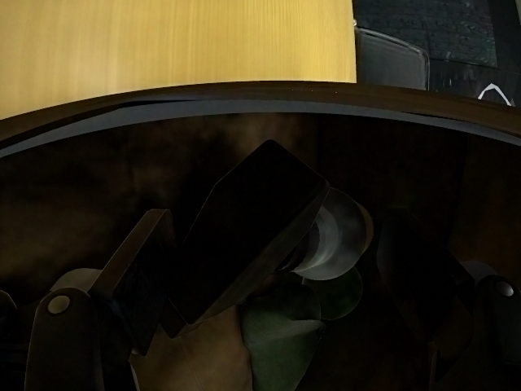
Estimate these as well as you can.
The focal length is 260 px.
The hand-frame displacement from the fingertips to point (147, 1) is 4.9 centimeters left, 8.2 centimeters up and 2.2 centimeters forward.
Relative to my fingers, point (322, 380) is on my right.
Viewed through the wrist-mounted camera, point (322, 380) is displaced vertically from the gripper's boresight by 19.9 centimeters down.
To face point (497, 182) head-on, the hand should translate 15.5 centimeters right and 0.1 centimeters up.
In the gripper's forward direction, the gap from the tips to point (497, 182) measures 4.6 centimeters.
